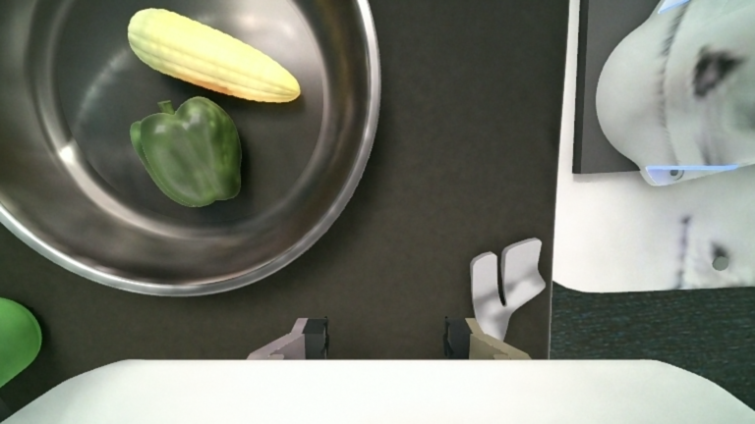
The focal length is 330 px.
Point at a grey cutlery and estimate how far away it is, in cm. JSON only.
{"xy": [514, 277], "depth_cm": 22.3}
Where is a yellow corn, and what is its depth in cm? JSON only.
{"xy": [186, 57], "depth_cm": 17.5}
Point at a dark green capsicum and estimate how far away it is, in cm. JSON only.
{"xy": [198, 134], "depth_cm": 17.2}
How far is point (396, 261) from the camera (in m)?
0.23
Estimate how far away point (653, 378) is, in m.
0.10
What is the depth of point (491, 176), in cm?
22.0
